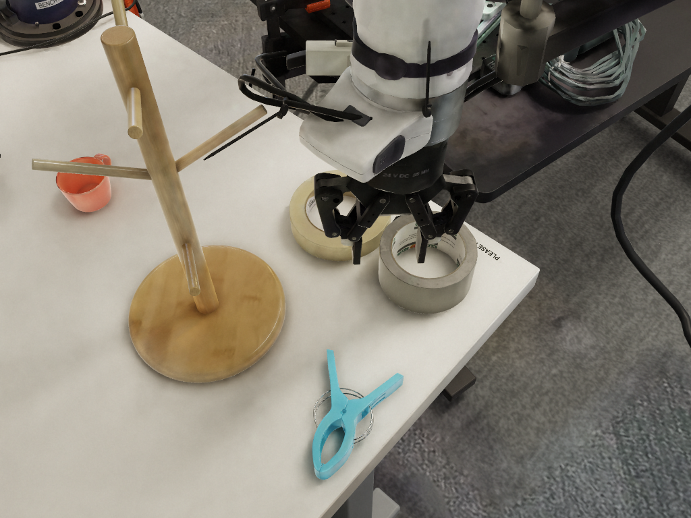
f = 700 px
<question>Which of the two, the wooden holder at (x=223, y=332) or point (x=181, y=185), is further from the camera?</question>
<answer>the wooden holder at (x=223, y=332)</answer>
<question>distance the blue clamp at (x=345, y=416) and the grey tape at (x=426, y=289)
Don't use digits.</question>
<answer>one hundred fifty millimetres</answer>
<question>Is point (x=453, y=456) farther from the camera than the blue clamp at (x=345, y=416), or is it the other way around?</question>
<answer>point (x=453, y=456)</answer>
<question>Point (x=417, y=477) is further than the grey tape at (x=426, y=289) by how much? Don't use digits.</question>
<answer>six hundred seventy-six millimetres</answer>
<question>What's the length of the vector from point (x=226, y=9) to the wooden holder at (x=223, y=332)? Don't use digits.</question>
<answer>one thousand eight hundred twenty-three millimetres</answer>
